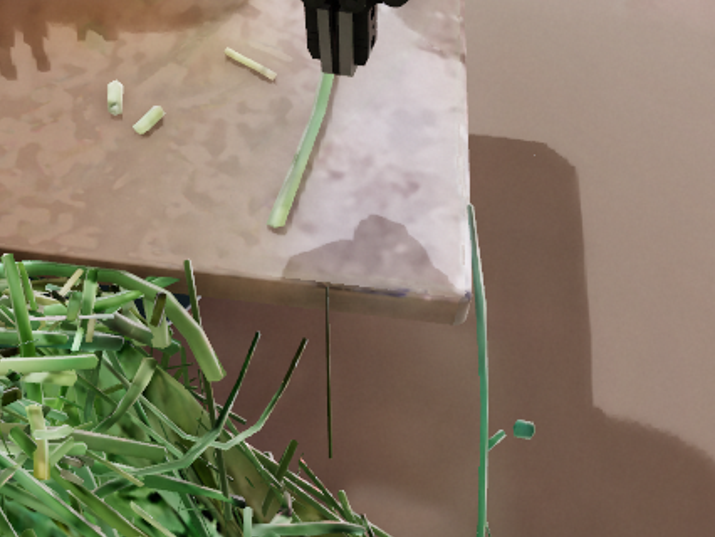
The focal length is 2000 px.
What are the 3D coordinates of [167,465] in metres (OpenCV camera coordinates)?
(-0.079, 0.081, 0.838)

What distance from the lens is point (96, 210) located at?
876mm

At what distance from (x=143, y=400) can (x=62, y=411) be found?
0.141 feet

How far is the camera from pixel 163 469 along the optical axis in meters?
0.837

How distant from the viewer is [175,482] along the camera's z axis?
849mm

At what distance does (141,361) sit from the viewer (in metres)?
0.852

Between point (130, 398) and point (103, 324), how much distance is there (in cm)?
3.3

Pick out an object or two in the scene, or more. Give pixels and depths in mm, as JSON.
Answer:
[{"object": "stray green onion leaf", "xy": [301, 155], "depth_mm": 915}]

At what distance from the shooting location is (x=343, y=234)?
889 mm

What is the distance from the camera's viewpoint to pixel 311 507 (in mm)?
937

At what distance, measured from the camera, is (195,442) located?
887mm

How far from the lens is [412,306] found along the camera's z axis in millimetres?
873

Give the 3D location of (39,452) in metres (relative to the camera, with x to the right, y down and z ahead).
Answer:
(-0.123, 0.071, 0.786)
